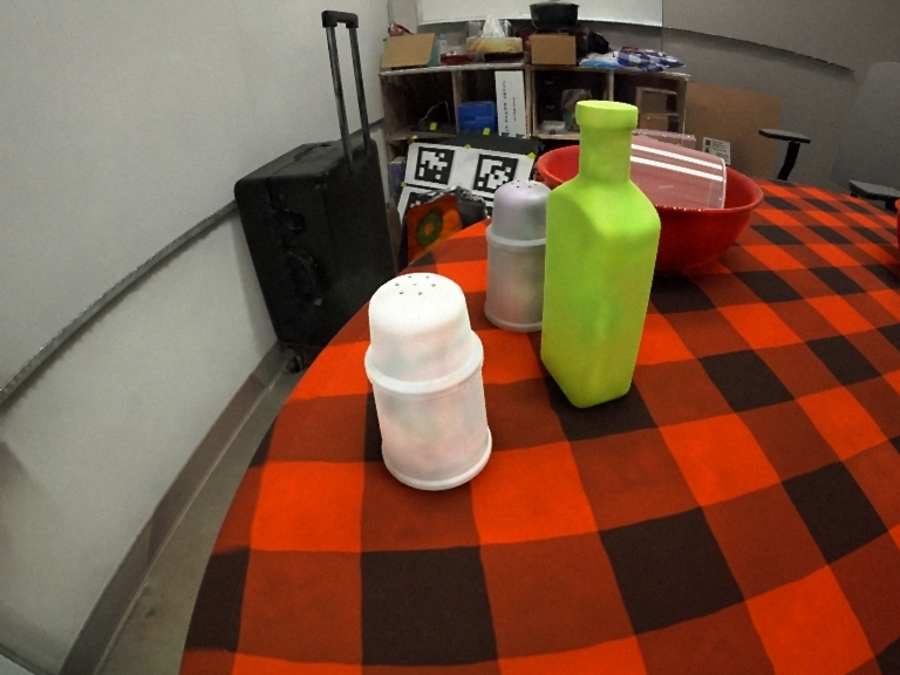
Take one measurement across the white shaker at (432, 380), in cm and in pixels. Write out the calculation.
Actual span ~ 3.5 cm
Endpoints: (372, 387), (481, 376)
Span in pixels = sqrt((481 - 372)**2 + (387 - 376)**2) = 110 px
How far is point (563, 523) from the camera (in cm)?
14.3
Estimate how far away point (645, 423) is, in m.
0.175
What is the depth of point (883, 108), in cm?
89.3
